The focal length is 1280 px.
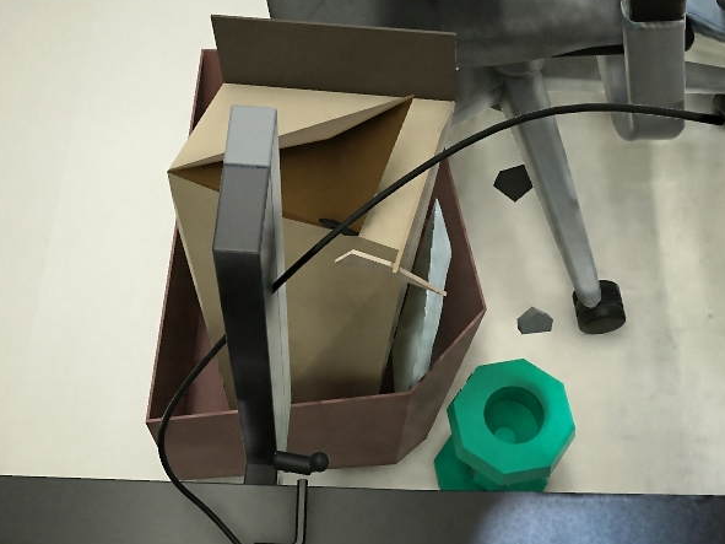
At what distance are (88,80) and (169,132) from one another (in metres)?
0.141

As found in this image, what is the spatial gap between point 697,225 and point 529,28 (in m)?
0.587

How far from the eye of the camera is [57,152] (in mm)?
1706

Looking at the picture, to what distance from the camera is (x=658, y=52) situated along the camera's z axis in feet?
3.794

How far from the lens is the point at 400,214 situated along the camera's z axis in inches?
40.75

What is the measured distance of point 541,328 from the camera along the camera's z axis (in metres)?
0.733

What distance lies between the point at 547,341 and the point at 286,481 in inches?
14.65

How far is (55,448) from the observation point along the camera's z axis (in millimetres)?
1530

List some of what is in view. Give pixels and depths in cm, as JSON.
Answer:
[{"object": "bent metal rod", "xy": [302, 490], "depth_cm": 78.6}, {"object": "green stand", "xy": [490, 448], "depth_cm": 132.5}]

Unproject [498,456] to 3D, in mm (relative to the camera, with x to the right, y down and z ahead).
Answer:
(141, 190, 1321)

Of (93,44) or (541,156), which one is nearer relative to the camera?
(541,156)

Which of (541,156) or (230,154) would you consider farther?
(541,156)

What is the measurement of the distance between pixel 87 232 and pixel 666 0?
2.801ft

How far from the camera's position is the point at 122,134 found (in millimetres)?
1722

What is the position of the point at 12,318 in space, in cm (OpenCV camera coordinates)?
(-43.5, 5.8, 160.1)

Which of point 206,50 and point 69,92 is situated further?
point 69,92

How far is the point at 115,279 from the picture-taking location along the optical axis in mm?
1629

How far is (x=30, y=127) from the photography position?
1.722 meters
